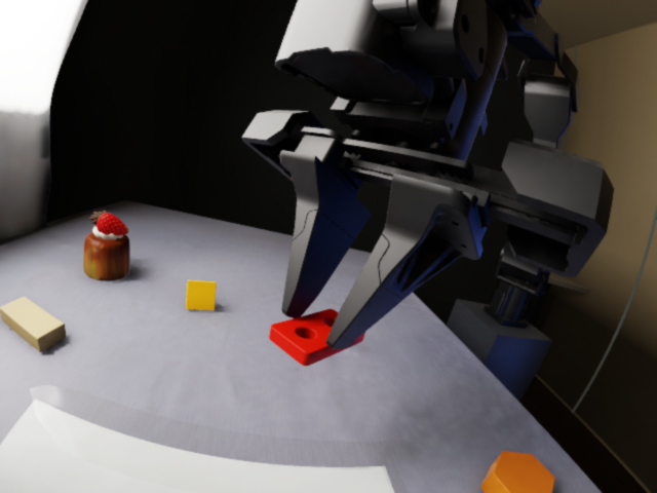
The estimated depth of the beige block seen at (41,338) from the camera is 13.7 centimetres.
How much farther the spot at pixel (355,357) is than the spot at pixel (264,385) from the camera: 6.7 centimetres.
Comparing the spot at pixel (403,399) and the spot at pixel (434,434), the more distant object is the spot at pixel (403,399).
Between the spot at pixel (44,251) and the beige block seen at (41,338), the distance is 19.8 centimetres.
